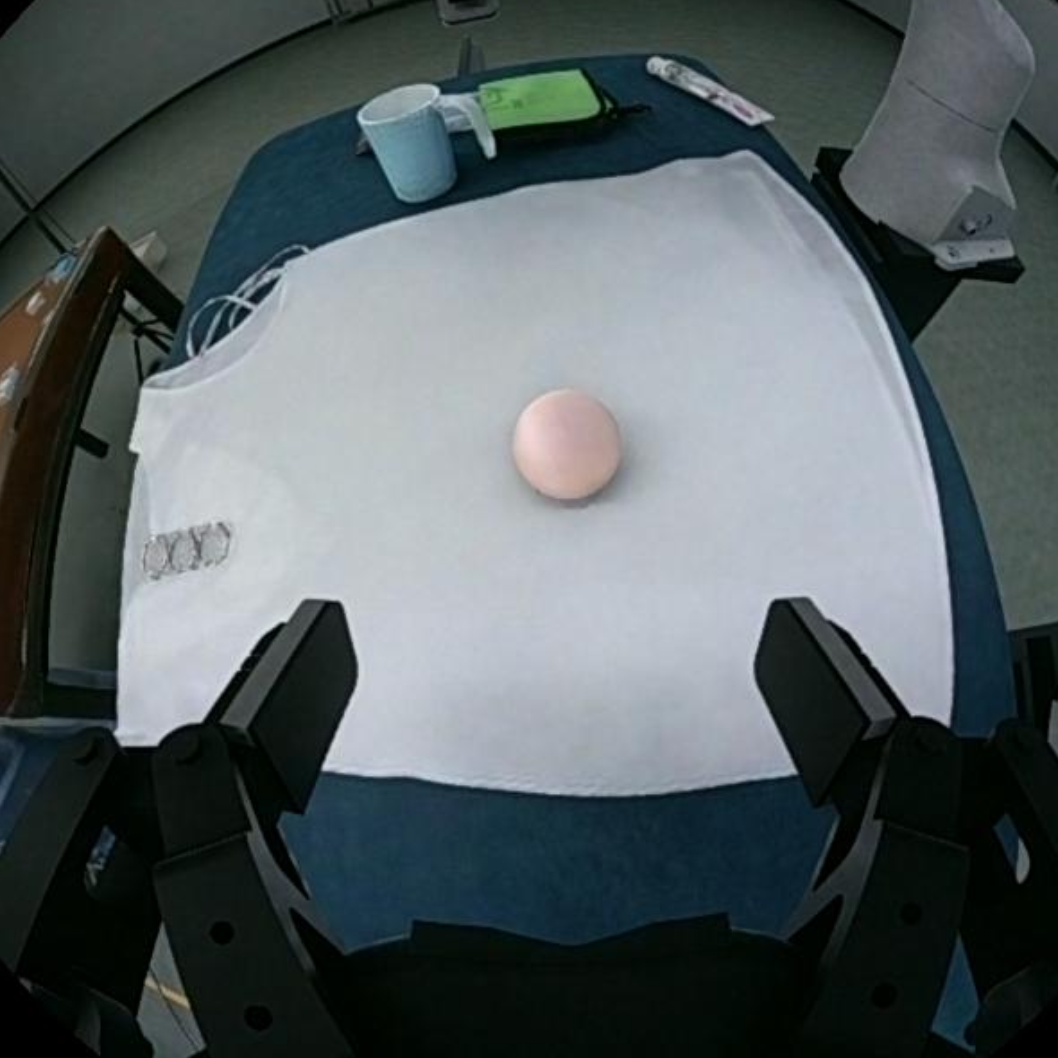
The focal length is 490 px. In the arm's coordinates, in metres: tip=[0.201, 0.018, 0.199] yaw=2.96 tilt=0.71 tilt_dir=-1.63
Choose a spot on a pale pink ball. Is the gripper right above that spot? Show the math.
Pale pink ball: at (556, 440)
Spot straight below the gripper: (582, 645)
Error right in the picture ≈ -0.009 m
Error up in the picture ≈ 0.100 m
Picture right, in the arm's axes = (cos(yaw), sin(yaw)) = (cos(2.96), sin(2.96)) = (-0.984, 0.181)
Picture up, in the arm's axes = (-sin(yaw), cos(yaw)) = (-0.181, -0.984)
Move = error right × picture right + error up × picture up = -0.009 × (-0.984, 0.181) + 0.100 × (-0.181, -0.984) = (-0.009, -0.100) m
Goal = tip + move = (0.201, 0.018) + (-0.009, -0.100) = (0.192, -0.082) m
Length of the move = √((-0.009)² + (-0.100)²) = 0.100 m
Lined up (within 0.02 m)? 0.100 ≥ 0.02, so no
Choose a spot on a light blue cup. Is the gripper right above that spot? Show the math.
Light blue cup: at (411, 126)
Spot straight below the gripper: (582, 645)
Error right in the picture ≈ -0.126 m
Error up in the picture ≈ 0.396 m
Picture right, in the arm's axes = (cos(yaw), sin(yaw)) = (cos(2.96), sin(2.96)) = (-0.984, 0.181)
Picture up, in the arm's axes = (-sin(yaw), cos(yaw)) = (-0.181, -0.984)
Move = error right × picture right + error up × picture up = -0.126 × (-0.984, 0.181) + 0.396 × (-0.181, -0.984) = (0.052, -0.412) m
Goal = tip + move = (0.201, 0.018) + (0.052, -0.412) = (0.253, -0.394) m
Length of the move = √(0.052² + (-0.412)²) = 0.415 m
Lined up (within 0.02 m)? 0.415 ≥ 0.02, so no
